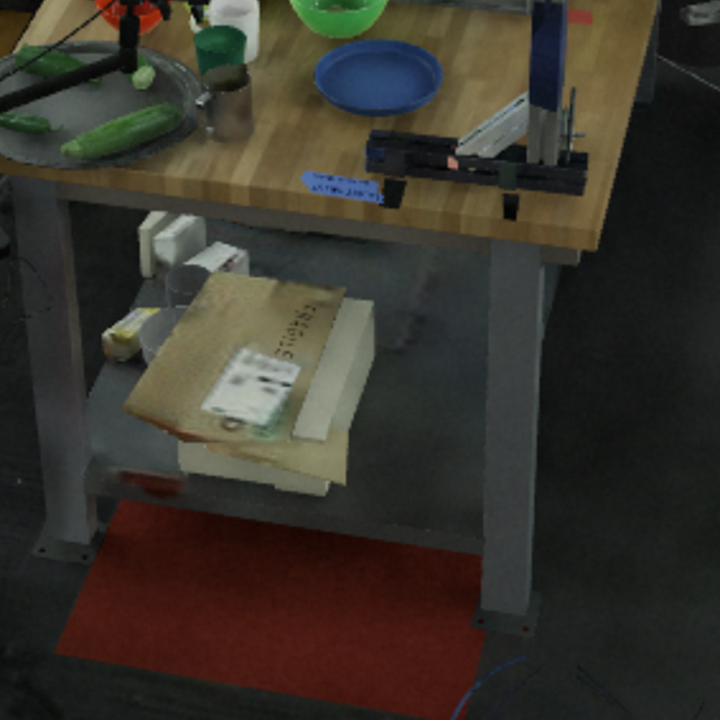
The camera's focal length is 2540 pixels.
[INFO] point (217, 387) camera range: 3.88 m
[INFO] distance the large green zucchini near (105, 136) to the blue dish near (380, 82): 0.42 m
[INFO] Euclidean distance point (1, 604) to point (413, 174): 0.99 m
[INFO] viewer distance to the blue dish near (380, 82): 3.65 m
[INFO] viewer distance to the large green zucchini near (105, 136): 3.49 m
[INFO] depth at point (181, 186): 3.49 m
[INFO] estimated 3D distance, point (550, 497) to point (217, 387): 0.59 m
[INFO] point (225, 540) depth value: 4.02 m
